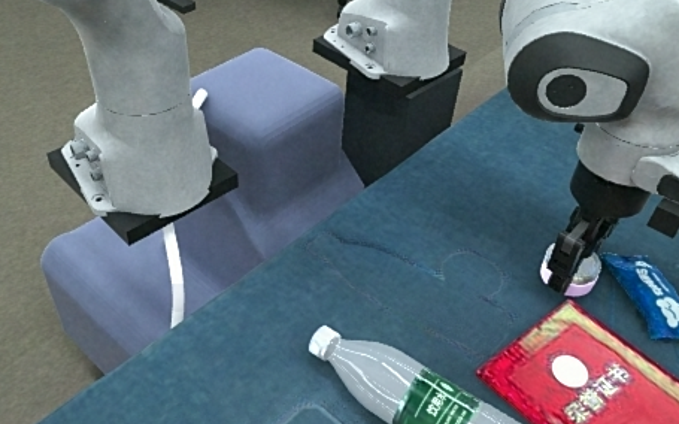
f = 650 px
Please verify whether the lens is less than 1900 mm from the spot at 554,197. Return JSON. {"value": true}
What's the distance from my viewpoint to the blue snack packet at 669,311 in millimeters? Return JSON. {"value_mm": 741}
Please compute the straight-line distance between the spot at 100,214 and the blue snack packet at 669,311. Measure in millimeters. Return JSON. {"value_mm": 665}
The spot at 152,169 to the spot at 554,197, how far in millimeters? Return JSON. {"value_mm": 527}
Work out how far the spot at 370,253 is from the camera's viewpoint. Measure in millimeters. Return JSON. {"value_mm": 797}
depth of the spot at 399,267
Measure in millimeters. Return JSON. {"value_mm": 782}
What's the spatial distance between the spot at 385,320 and the spot at 100,99 in millimeters? Return JSON. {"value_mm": 401}
